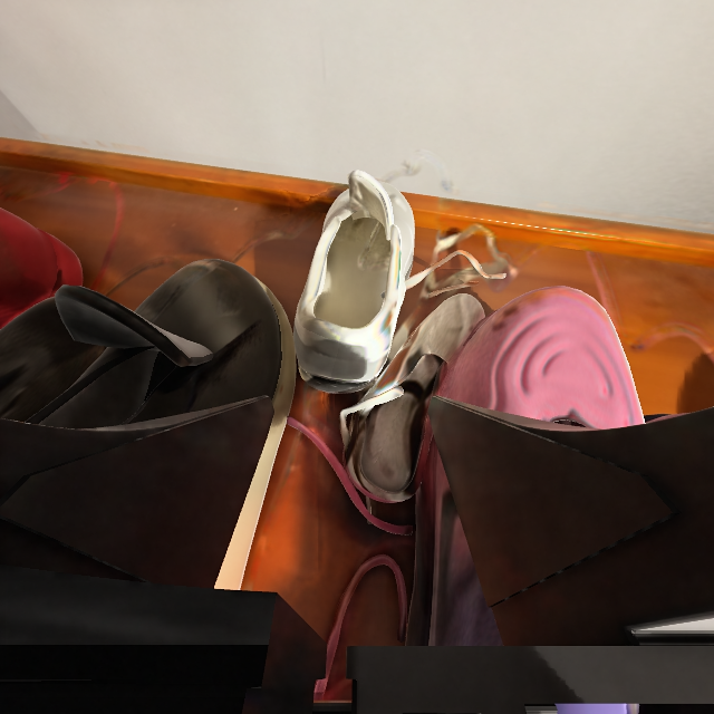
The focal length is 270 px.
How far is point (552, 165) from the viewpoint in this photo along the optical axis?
306 millimetres

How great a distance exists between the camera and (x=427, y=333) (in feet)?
0.675

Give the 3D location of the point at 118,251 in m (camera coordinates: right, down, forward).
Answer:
(-0.248, -0.110, 0.283)

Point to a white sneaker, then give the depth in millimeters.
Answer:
[348, 293], 234 millimeters

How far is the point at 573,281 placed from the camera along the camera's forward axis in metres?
0.277

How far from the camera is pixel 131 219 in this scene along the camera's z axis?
30.2cm

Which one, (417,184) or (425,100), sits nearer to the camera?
(425,100)

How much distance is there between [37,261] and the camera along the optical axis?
221 millimetres

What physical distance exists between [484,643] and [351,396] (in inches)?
6.01

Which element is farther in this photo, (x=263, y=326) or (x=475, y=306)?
(x=475, y=306)

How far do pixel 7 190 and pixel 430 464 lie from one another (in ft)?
1.791

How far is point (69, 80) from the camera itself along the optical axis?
0.318m

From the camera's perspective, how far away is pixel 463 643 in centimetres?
10.8

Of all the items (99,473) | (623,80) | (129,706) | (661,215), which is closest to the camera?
(129,706)

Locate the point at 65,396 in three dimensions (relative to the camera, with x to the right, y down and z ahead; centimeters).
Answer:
(-13.3, 1.8, 12.4)

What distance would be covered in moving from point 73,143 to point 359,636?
663mm

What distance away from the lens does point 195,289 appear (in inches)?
7.49

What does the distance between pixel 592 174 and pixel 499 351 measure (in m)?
0.310
